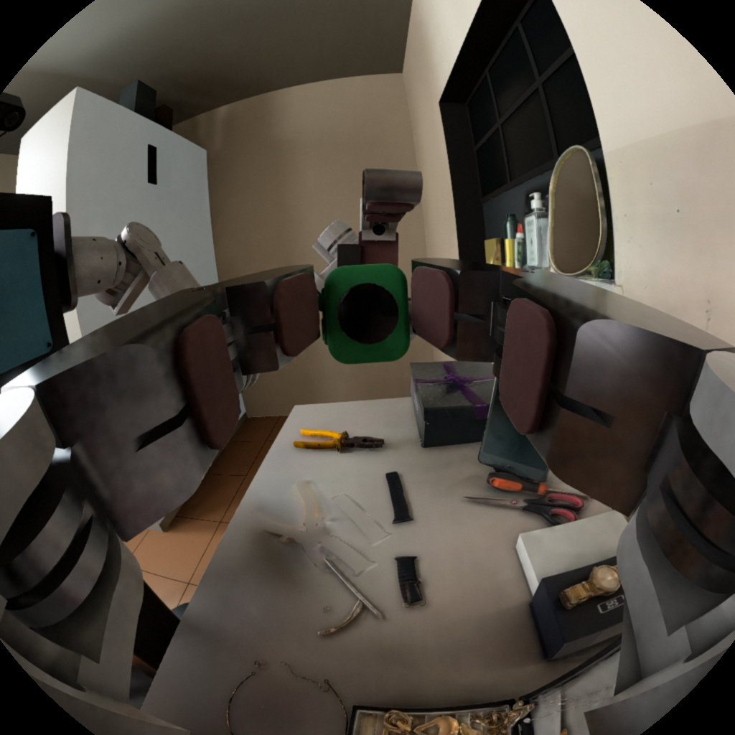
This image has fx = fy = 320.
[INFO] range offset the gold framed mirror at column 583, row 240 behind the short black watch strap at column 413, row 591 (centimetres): 13
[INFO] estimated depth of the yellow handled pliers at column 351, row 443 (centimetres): 66
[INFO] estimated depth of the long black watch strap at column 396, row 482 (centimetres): 54
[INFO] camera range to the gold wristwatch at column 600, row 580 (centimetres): 22
